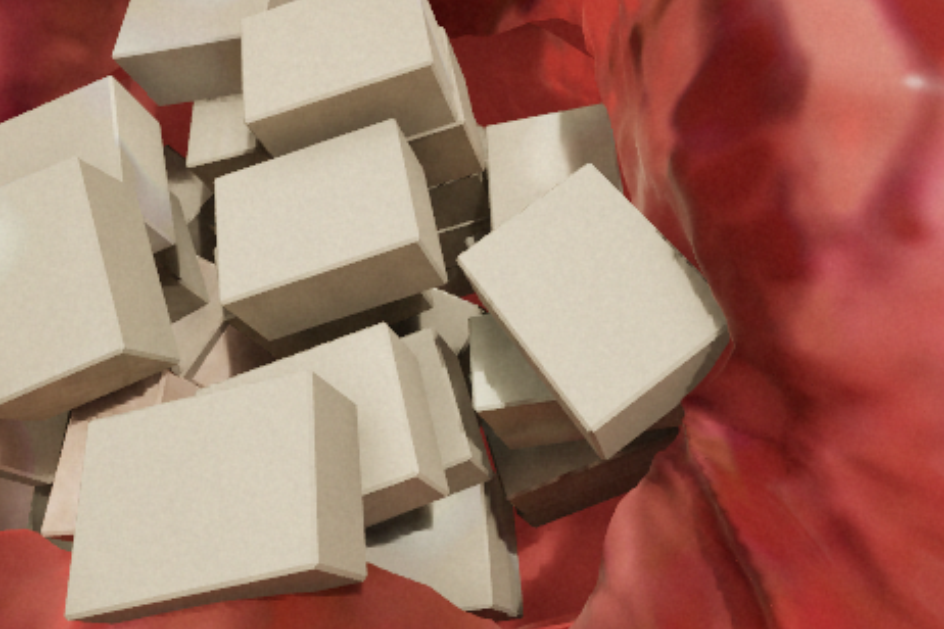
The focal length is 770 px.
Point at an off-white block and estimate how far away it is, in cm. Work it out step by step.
Position in the image: (162, 540)
Opposite edges: (192, 396), (224, 600)
Apparent span = √((224 - 192)² + (600 - 396)²) = 206 px
Real span ≈ 2.8 cm
Depth = focal length · real span / apparent span = 770 · 2.8 / 206 = 10.5 cm
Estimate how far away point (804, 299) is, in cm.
9.0
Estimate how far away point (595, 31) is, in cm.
15.2
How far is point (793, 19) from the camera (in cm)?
9.4
